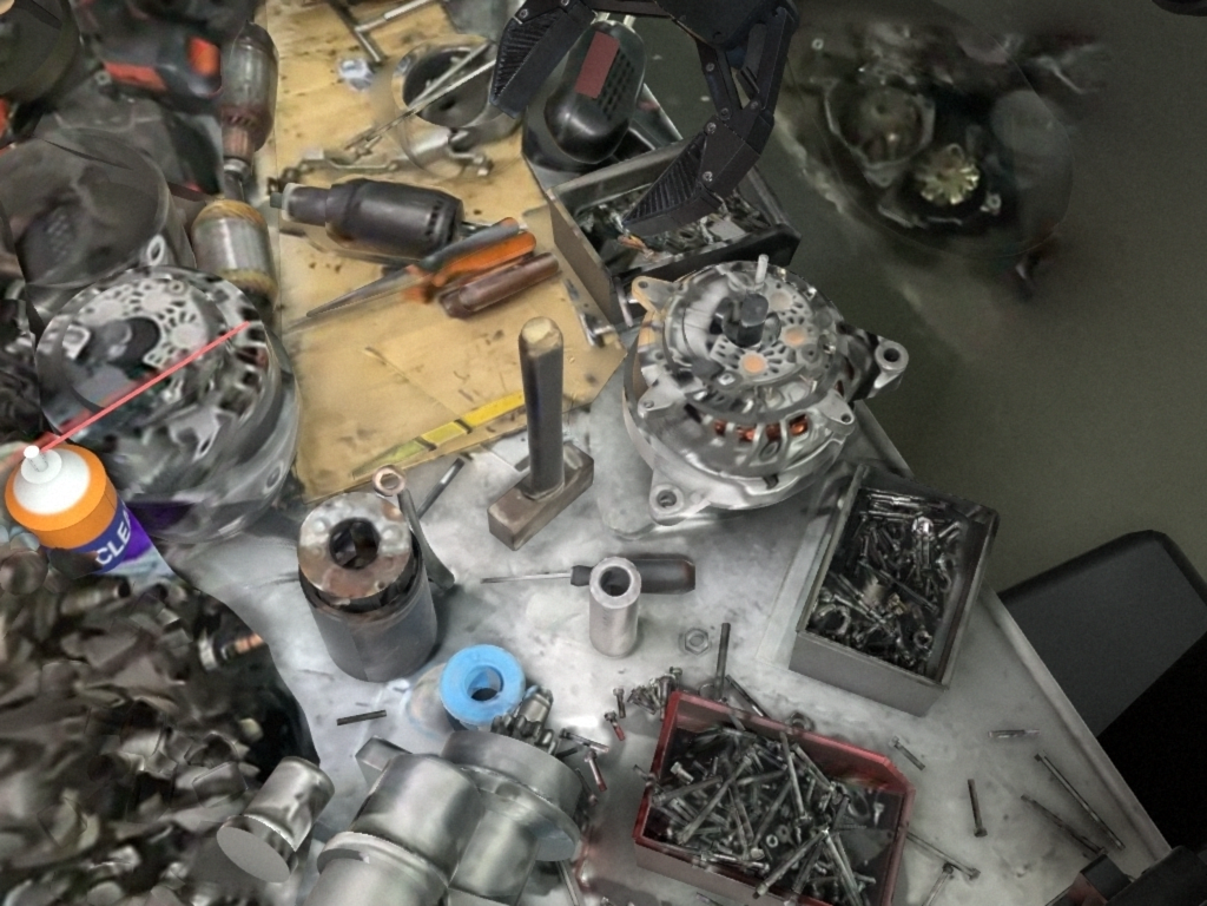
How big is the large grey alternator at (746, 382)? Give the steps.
Actual size ~ 18.8 cm
Edges: (622, 408), (905, 349)
Size in pixels = sqrt((905 - 622)**2 + (408 - 349)**2) = 289 px
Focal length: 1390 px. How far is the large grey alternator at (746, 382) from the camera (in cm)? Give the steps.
Depth = focal length * actual size / size in pixels = 1390 * 18.8 / 289 = 90.4 cm
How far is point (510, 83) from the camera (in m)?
0.752
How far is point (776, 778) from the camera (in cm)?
84.0
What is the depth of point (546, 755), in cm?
80.8
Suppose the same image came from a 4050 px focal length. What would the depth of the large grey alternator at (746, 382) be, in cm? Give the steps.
Depth = focal length * actual size / size in pixels = 4050 * 18.8 / 289 = 263.5 cm
